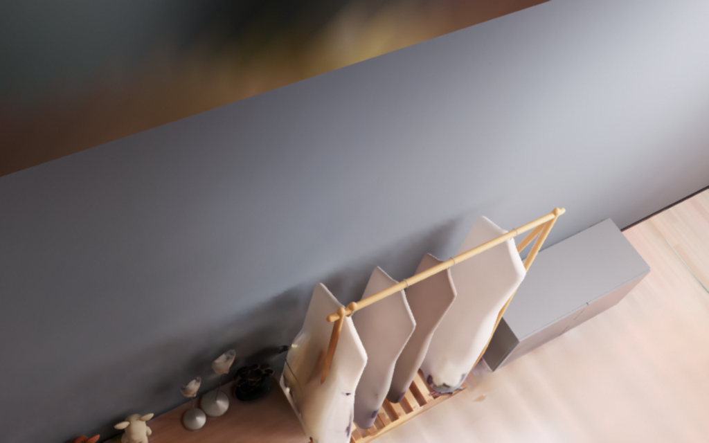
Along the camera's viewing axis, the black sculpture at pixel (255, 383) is 11.4 ft out.
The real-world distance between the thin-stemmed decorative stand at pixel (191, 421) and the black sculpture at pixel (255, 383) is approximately 1.0 ft.
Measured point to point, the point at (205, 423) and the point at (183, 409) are 0.4 ft apart.
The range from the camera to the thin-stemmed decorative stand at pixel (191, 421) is 11.3 ft.
